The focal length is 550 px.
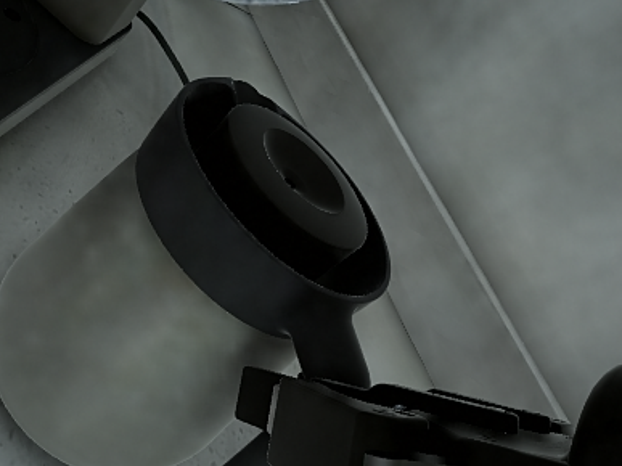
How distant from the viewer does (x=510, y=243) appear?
0.616m

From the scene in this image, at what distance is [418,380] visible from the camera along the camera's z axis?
616 mm

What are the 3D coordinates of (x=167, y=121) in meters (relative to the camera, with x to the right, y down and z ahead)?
(-0.060, -0.046, 0.222)

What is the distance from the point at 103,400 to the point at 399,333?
44.3 centimetres

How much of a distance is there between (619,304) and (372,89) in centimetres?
36.1

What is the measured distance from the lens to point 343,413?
13.8cm

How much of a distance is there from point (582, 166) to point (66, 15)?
1.648ft

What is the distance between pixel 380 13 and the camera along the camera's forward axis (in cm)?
72.6

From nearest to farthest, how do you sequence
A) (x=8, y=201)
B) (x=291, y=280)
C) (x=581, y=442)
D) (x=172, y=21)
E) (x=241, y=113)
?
(x=581, y=442)
(x=291, y=280)
(x=241, y=113)
(x=8, y=201)
(x=172, y=21)

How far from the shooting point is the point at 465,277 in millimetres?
619

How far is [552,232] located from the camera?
59.3 cm

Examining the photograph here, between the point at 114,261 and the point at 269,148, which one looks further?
the point at 269,148

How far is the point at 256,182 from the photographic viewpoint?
8.58 inches

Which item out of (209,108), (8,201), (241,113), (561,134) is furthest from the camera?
(561,134)

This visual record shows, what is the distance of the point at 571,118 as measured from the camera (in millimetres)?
588

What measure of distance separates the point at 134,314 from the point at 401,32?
23.29 inches

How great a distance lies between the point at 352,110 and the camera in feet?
2.349

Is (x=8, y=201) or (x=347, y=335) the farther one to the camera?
(x=8, y=201)

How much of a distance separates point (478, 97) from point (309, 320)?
503 millimetres

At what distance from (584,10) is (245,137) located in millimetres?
502

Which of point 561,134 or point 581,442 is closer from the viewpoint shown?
point 581,442

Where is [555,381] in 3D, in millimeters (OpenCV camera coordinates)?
(242, 148, 584)

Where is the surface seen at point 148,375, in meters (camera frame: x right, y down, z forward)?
(-0.071, 0.062, 0.235)
